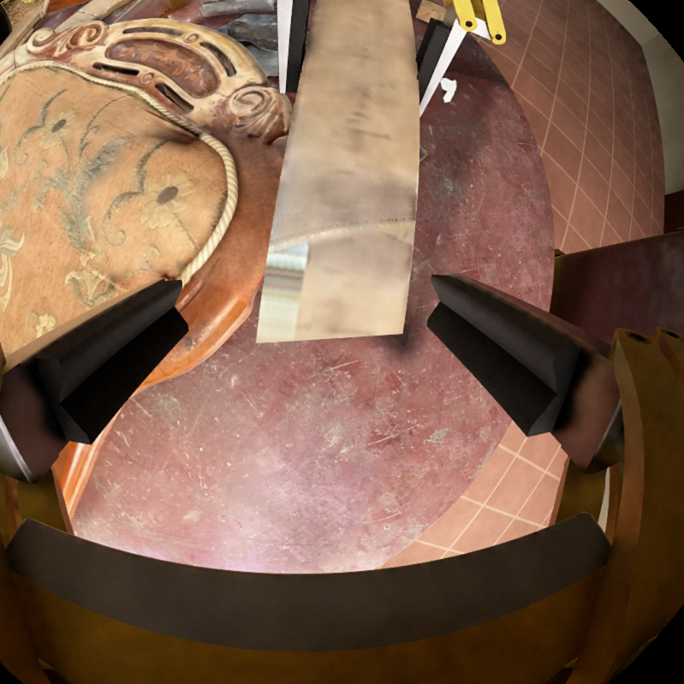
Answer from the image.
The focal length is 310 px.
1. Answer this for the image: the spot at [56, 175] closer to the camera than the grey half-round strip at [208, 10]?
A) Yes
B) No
A) Yes
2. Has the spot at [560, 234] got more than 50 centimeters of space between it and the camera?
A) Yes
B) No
A) Yes
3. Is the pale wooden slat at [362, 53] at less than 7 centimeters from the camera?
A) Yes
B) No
B) No
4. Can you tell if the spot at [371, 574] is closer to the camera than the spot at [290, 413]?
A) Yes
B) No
A) Yes
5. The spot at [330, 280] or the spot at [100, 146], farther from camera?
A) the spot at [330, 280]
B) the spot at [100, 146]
B) the spot at [100, 146]
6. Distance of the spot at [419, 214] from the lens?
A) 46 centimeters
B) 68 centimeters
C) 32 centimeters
C) 32 centimeters
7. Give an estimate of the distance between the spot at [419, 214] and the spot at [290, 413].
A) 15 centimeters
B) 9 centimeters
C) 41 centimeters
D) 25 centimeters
D) 25 centimeters
